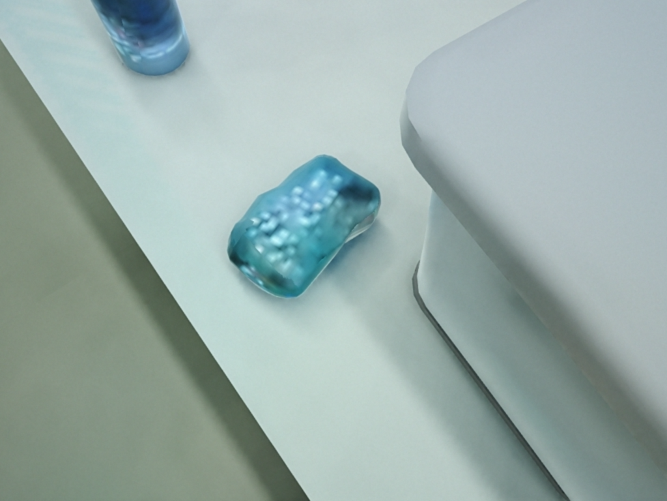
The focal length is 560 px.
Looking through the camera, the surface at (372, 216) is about forty-five centimetres away.
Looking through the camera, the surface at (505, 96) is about twenty-four centimetres away.
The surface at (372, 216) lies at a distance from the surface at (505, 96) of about twenty-two centimetres.
